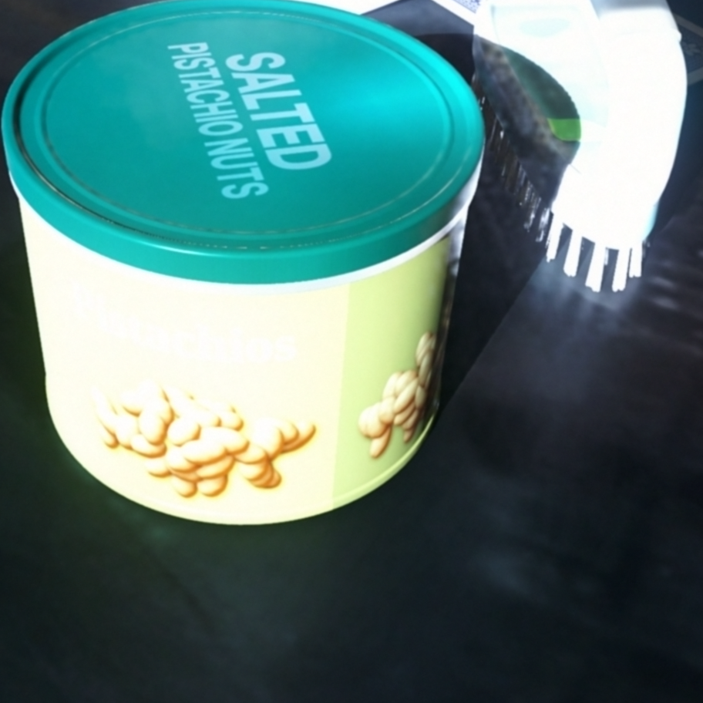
[request] Compute the depth of point 21,188 in camera coordinates. (in centimeters) Digits only.
[reply] 20.1
[request] Given point 380,146 and the white scrub brush at 550,70, return the one farther from the camera.
[reply] white scrub brush at 550,70
[request] Hey, which is nearer the camera, point 583,188 or point 692,688?
[reply] point 692,688
[request] What's the depth of the teal lidded jar at 216,408 in this frame (centimeters)? Digits only.
[reply] 21.0
[request] Work out how far the teal lidded jar at 216,408 is from the white scrub brush at 550,70. (in centimeters) Digits only.
[reply] 15.2
